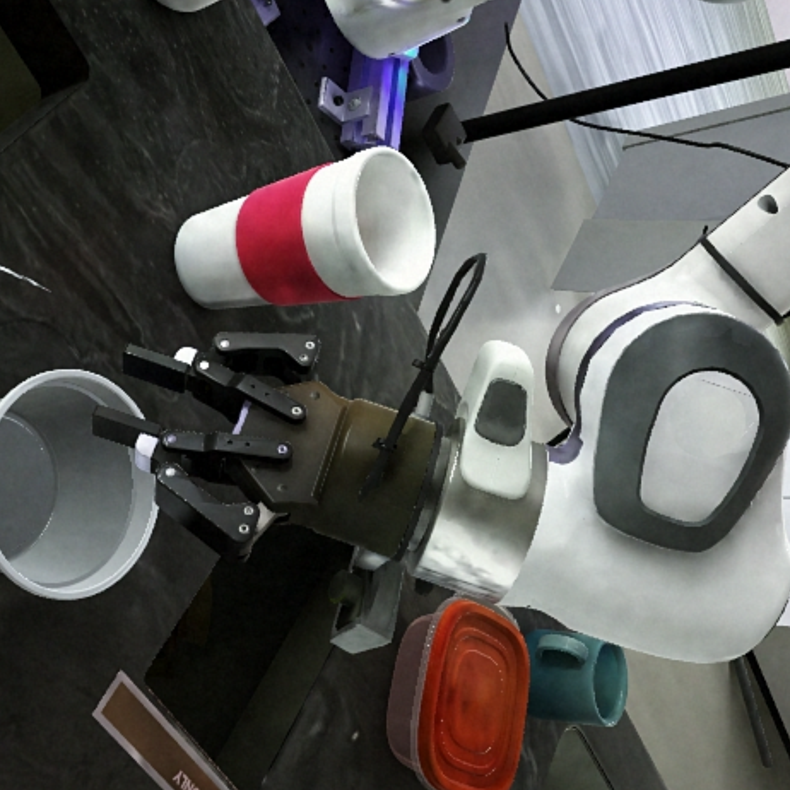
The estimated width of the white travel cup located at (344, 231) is eight centimetres.
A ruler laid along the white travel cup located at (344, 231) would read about seventeen centimetres.
